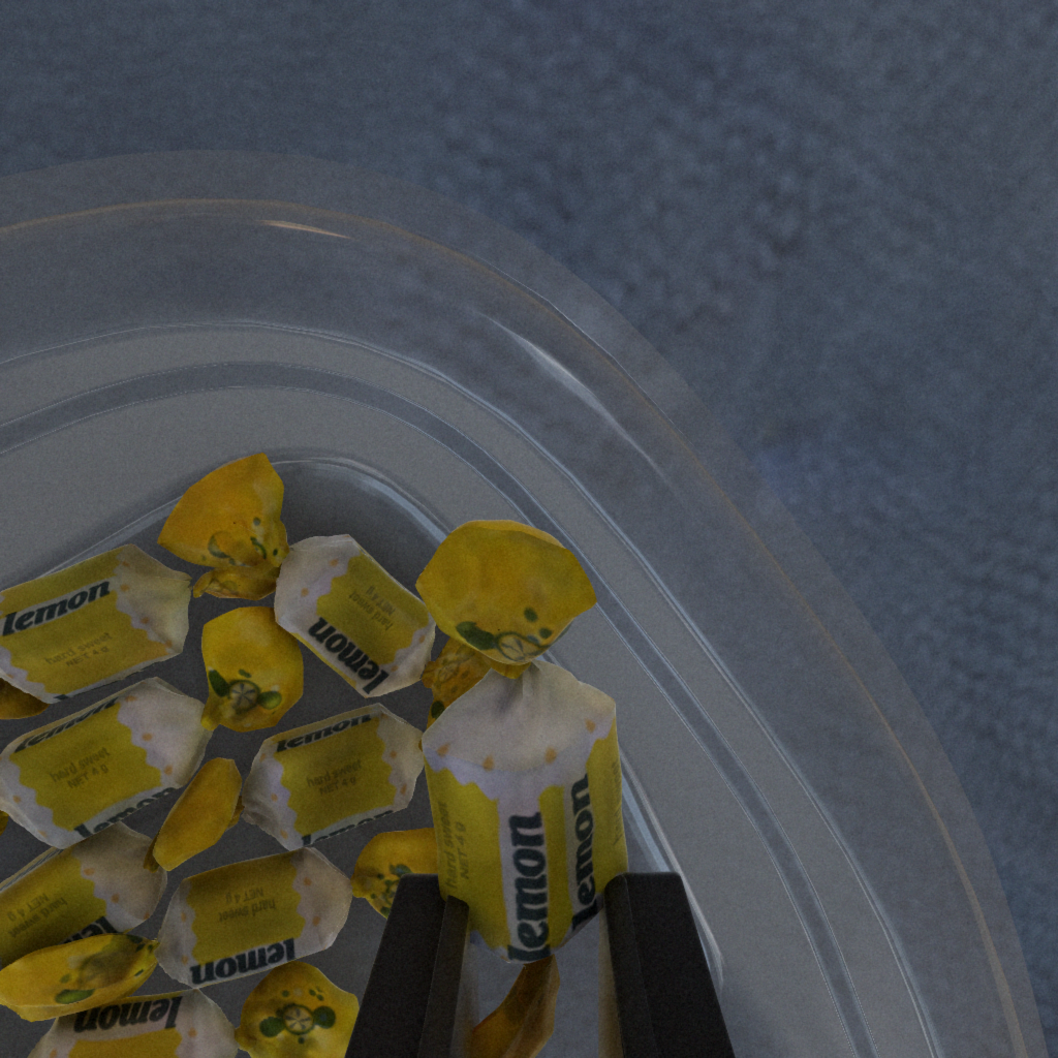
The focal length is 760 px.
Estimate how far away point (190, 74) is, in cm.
9.8
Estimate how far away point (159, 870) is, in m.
0.10
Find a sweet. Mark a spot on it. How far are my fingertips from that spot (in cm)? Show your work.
Where the fingertips would meet: pixel (534, 968), depth ≈ 7.1 cm
Sweet: pixel (503, 848), depth ≈ 5.9 cm
Ahead = object depth - fingertip depth = 5.9 - 7.1 = -1.2 cm
Right of the fingertips ≈ -0.2 cm
Down from the fingertips ≈ -1.6 cm
Total distance = √(ahead² + right² + down²) = √((-1.2)² + (-0.2)² + (-1.6)²) = 2.0 cm
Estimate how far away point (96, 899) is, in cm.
9.7
